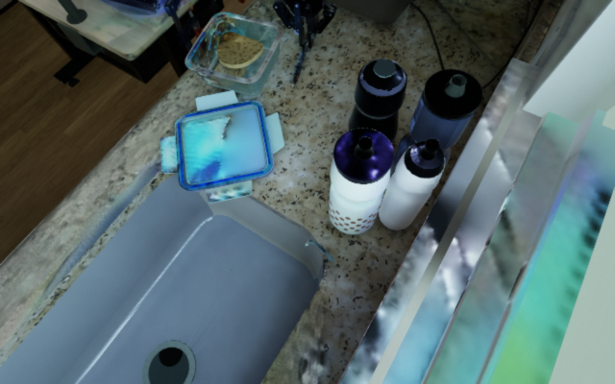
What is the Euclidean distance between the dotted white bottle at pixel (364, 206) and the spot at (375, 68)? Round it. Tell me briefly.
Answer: Approximately 19 centimetres.
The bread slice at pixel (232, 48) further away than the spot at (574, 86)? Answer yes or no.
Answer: yes
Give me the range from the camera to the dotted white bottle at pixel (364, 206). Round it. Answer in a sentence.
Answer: Its depth is about 49 centimetres.
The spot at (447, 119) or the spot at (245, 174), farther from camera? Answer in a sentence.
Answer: The spot at (245, 174) sits farther back.
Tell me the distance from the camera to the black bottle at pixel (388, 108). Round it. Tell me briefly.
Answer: Estimated at 49 centimetres.
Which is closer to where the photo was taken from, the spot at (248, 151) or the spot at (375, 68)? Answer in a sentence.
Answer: The spot at (375, 68) is the nearer one.
